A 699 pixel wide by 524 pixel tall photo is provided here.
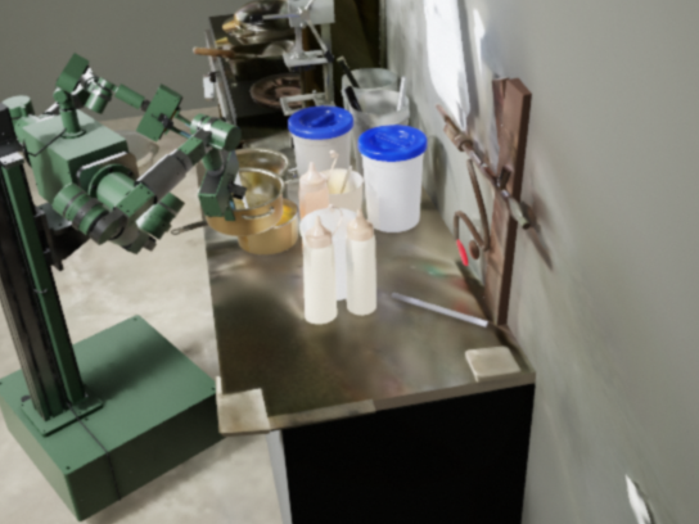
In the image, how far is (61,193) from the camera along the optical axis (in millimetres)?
1636

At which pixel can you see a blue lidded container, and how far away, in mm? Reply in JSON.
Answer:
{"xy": [391, 185], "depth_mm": 2310}

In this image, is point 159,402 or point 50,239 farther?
point 159,402

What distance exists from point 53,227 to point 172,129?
1.789ft

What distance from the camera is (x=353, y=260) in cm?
200.1

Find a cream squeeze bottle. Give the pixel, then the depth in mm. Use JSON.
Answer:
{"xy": [365, 253], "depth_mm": 1989}

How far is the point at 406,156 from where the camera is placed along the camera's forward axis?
225.6 cm

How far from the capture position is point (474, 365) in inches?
74.85

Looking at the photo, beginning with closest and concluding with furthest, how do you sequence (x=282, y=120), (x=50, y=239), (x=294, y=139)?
(x=50, y=239) < (x=294, y=139) < (x=282, y=120)

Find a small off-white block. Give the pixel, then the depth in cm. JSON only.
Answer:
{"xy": [482, 365], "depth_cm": 190.1}

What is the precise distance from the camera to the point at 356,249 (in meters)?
1.98

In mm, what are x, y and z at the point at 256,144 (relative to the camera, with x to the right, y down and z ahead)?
(-292, -368, 2774)

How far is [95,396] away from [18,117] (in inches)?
32.67

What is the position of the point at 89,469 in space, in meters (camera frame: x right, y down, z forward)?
(-0.708, 0.565, 2.391)

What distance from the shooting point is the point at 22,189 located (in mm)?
2137

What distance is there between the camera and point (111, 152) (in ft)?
7.17

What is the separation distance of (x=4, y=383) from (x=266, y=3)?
169.1 centimetres

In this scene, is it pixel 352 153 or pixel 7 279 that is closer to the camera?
pixel 7 279

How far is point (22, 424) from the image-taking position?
253.2cm

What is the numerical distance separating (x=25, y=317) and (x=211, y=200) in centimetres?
73.6
